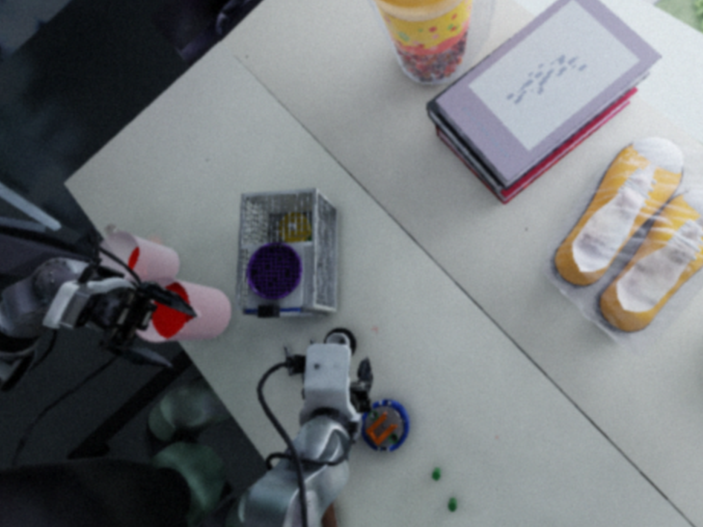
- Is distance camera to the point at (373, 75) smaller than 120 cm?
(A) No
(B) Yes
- B
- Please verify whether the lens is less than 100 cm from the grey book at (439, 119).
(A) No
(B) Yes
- B
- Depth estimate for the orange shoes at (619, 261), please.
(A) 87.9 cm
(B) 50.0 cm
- B
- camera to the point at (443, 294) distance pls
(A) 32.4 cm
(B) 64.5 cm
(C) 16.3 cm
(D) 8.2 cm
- B
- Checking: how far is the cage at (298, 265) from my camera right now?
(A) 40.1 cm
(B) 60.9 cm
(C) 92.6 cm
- B
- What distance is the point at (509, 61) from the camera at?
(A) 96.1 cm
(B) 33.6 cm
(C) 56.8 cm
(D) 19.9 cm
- C
